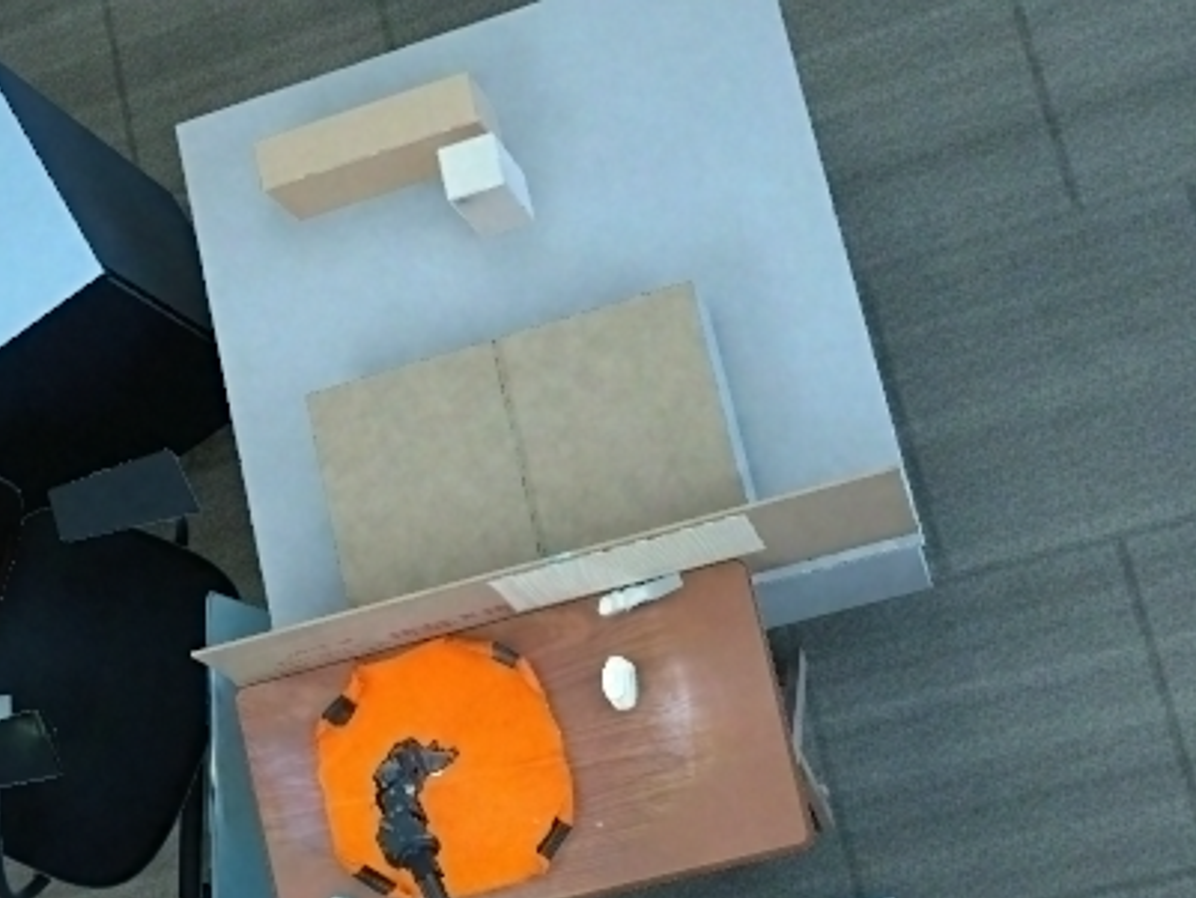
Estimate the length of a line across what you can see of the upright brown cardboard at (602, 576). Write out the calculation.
Real size ≈ 84.6 cm
Edge pixels: (221, 674), (909, 498)
Size in the image = √((909 − 221)² + (674 − 498)²) = 710 px
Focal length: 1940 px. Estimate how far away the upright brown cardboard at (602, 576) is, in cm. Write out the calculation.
Depth = focal length × real size / size in the image = 1940 × 84.6 / 710 = 231.2 cm
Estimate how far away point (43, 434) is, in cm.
295.7
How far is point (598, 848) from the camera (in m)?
2.279
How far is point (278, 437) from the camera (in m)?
2.597
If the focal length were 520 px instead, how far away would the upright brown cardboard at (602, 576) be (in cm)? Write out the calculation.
Depth = focal length × real size / size in the image = 520 × 84.6 / 710 = 62.0 cm
